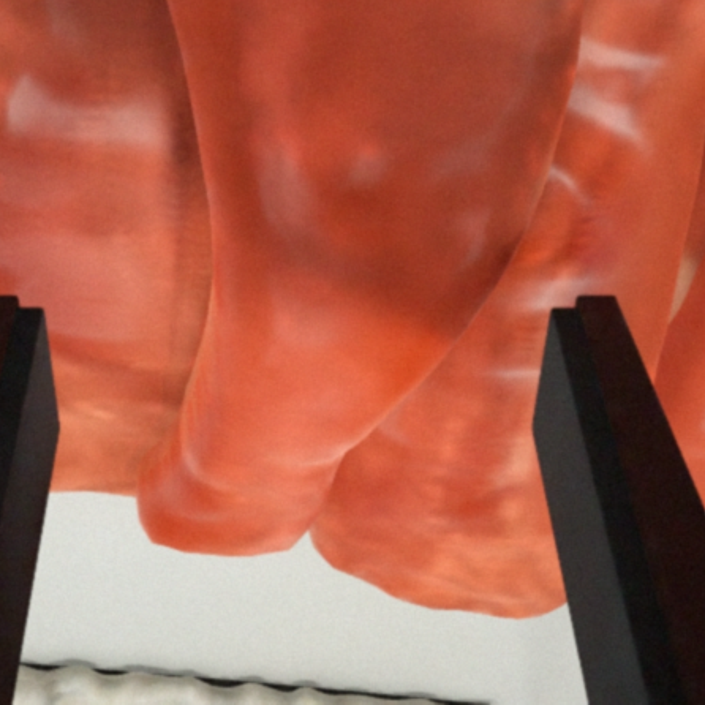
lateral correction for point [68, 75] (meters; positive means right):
-0.03
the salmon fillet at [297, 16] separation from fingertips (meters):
0.04
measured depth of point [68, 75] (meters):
0.17
